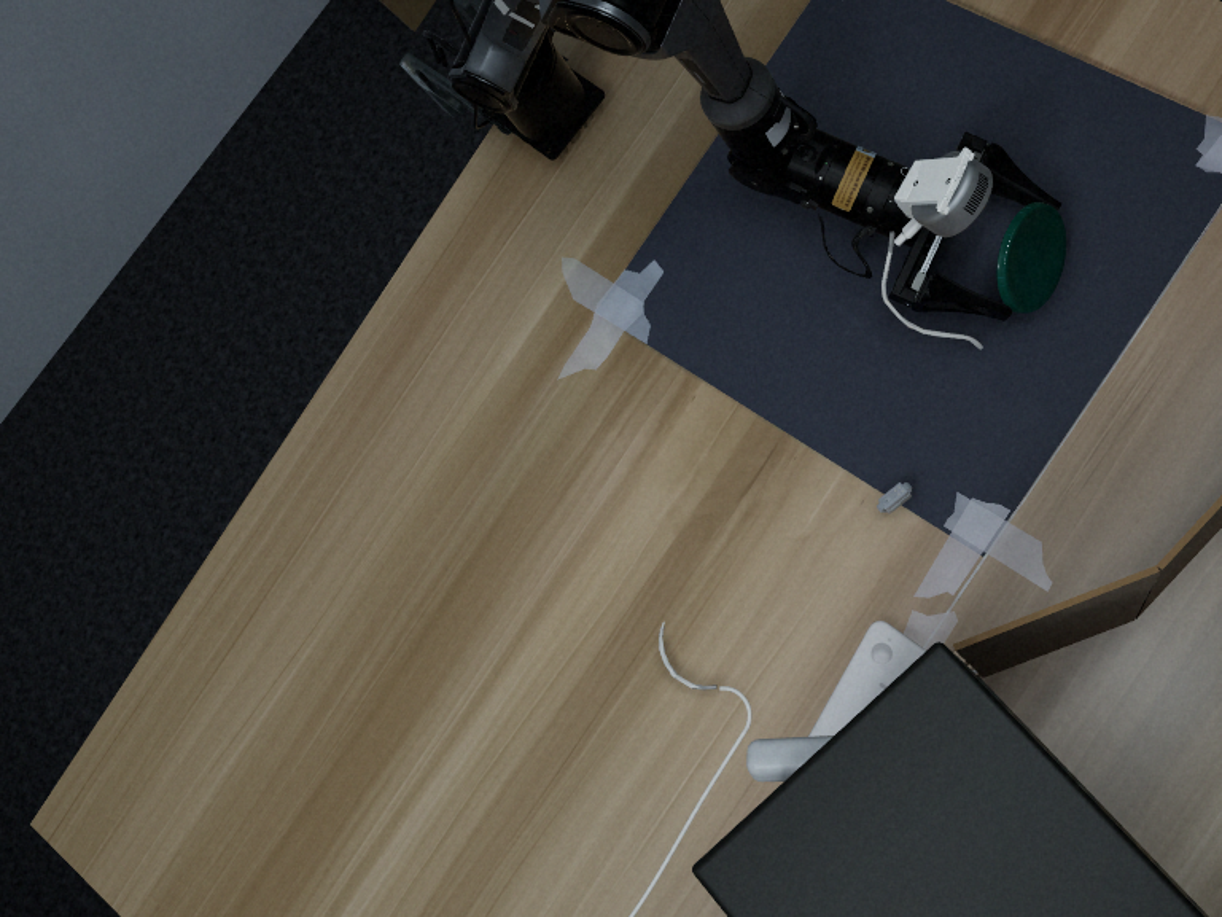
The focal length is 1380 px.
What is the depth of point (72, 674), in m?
2.200
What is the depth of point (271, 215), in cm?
226.1
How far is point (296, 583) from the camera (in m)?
1.290
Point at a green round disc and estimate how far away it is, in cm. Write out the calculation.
Location: (1028, 260)
Edge pixels: (1018, 313), (1045, 204)
Size in pixels = sqrt((1045 - 1018)**2 + (313 - 204)**2) = 112 px
True size ~ 8.7 cm
Distance = focal length * true size / size in pixels = 1380 * 8.7 / 112 = 107.2 cm
